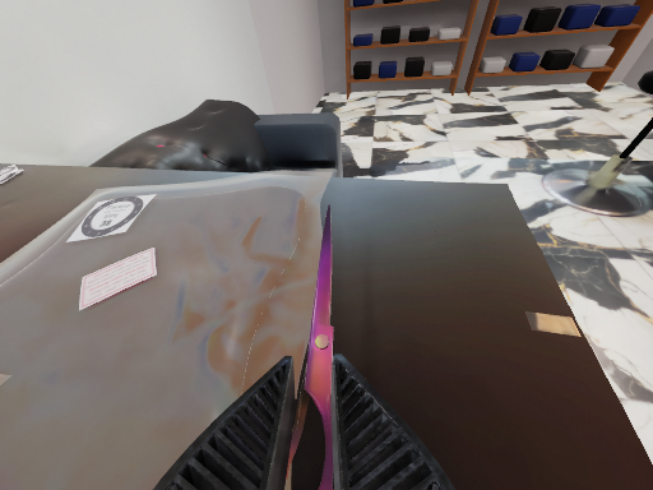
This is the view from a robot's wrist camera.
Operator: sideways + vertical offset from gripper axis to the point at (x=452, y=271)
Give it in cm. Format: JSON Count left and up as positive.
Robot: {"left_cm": -9.9, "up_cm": 0.2}
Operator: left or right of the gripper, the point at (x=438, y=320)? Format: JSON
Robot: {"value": "right"}
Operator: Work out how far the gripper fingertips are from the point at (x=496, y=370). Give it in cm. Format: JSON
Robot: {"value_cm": 10.9}
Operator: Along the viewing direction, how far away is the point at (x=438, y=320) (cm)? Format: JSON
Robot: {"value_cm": 15.2}
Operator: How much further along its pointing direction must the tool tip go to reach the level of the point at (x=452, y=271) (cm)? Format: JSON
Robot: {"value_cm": 9.4}
